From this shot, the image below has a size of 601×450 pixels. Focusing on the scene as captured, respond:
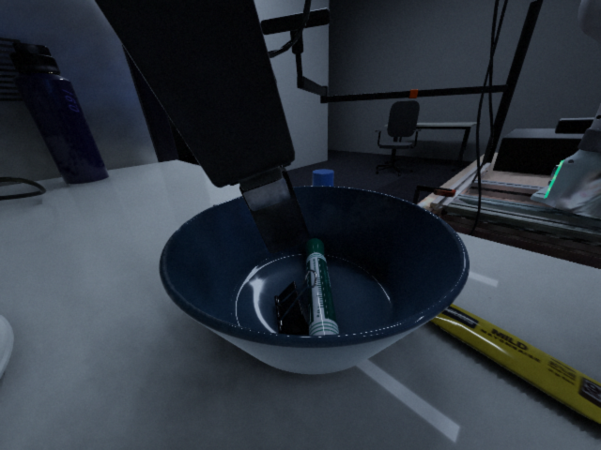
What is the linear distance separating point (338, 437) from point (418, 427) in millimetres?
37

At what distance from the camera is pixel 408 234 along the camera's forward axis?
17.3 cm

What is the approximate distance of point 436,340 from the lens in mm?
145

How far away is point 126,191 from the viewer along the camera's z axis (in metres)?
0.486

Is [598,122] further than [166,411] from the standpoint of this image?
Yes

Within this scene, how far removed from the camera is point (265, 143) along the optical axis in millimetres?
64

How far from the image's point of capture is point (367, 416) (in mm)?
110

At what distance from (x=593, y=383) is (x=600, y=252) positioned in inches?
18.64

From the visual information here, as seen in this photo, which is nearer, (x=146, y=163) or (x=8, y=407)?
(x=8, y=407)

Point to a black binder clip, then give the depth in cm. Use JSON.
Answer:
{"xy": [292, 307], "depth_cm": 15.0}

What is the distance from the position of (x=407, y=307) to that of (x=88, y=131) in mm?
769

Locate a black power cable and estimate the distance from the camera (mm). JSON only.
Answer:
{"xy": [42, 191], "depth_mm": 443}

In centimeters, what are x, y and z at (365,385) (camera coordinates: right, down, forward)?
(3.5, 8.7, 12.3)

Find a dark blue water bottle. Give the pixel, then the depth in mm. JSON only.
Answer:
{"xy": [47, 96], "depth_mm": 484}

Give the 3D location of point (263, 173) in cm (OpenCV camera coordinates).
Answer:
(-1.3, -1.8, 8.2)

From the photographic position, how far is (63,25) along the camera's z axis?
23.06 inches

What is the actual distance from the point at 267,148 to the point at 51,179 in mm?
886

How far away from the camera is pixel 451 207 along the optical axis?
1.766 ft

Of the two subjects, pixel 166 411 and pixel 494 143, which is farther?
pixel 494 143

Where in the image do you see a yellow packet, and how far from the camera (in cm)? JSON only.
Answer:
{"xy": [529, 368], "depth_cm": 11.9}

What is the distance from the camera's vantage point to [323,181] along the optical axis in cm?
30.7
